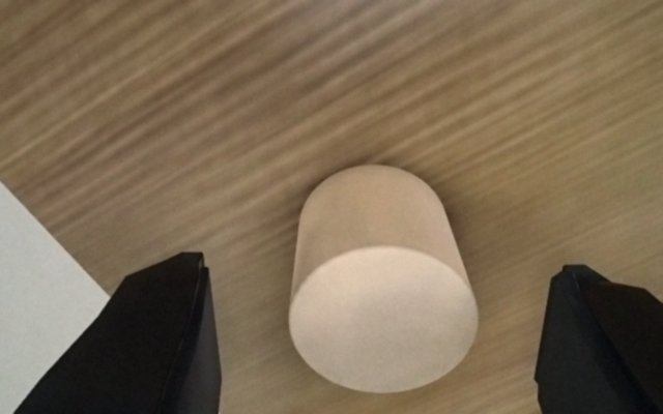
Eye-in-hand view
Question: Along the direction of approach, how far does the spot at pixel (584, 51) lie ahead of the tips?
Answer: Approximately 3.0 cm.

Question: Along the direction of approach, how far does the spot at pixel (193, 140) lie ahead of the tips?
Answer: Approximately 3.0 cm.

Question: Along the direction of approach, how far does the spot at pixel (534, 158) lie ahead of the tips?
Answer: Approximately 3.0 cm.

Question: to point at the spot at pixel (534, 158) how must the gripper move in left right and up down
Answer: I'd say 3.0 cm right and 1.3 cm up.

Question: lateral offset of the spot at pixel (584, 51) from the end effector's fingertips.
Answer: 3.6 cm right or so.

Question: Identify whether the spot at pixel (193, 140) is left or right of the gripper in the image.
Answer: My answer: left.

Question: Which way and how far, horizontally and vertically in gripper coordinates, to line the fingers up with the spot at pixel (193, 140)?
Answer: Go 3.3 cm left and 1.7 cm up.

